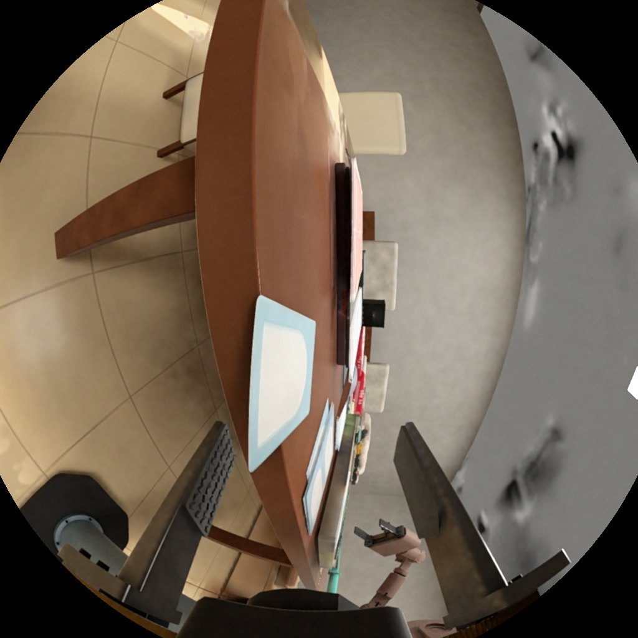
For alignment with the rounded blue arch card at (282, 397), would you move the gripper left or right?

left

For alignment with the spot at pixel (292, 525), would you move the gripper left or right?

left

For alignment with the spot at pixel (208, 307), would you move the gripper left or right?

left

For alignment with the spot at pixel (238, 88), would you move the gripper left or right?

left

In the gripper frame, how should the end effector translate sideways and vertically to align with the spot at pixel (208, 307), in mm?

left by 65 mm and up by 58 mm

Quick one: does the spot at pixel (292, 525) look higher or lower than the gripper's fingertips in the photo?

lower

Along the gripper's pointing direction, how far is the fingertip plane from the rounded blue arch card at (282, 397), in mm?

56 mm

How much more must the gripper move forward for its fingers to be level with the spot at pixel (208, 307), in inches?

2 in

